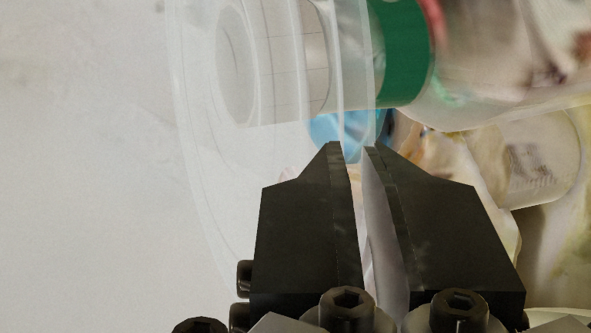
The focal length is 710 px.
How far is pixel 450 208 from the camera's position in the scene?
0.092 m

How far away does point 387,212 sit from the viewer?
0.095m

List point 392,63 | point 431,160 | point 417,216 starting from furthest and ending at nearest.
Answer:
1. point 431,160
2. point 392,63
3. point 417,216

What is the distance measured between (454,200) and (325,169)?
0.073 ft

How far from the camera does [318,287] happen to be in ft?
0.248

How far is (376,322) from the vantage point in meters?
0.067

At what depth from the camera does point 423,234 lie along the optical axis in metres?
0.086

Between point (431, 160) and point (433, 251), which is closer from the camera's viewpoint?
point (433, 251)

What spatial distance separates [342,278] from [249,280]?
1.9 cm

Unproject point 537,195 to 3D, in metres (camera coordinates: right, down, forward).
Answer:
(0.118, 0.014, 0.346)

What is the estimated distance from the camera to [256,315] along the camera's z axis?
2.99 inches

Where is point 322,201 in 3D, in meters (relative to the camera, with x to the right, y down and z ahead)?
(0.004, 0.005, 0.094)

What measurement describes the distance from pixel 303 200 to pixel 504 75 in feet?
0.374

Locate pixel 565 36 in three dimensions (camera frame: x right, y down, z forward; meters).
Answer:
(0.074, -0.035, 0.193)

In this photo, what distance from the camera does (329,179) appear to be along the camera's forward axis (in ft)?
0.336

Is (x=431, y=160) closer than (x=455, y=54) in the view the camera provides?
No

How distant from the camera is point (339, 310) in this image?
6.3 centimetres

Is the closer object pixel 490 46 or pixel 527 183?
pixel 490 46

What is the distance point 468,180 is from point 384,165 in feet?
0.819

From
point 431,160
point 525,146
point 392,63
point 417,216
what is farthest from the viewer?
point 431,160

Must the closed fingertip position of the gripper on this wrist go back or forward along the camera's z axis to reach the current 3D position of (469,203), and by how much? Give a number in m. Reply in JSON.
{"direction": "back", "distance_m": 0.043}

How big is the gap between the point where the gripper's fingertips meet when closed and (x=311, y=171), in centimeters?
3.0

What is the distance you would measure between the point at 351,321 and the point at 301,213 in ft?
0.098

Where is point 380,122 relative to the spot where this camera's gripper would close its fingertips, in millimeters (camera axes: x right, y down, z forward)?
(49, -28, 356)

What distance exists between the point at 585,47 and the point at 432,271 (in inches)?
5.52

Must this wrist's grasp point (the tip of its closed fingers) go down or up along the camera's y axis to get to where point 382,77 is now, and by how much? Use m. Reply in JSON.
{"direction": "up", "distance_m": 0.021}

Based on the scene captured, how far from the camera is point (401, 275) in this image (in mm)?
82
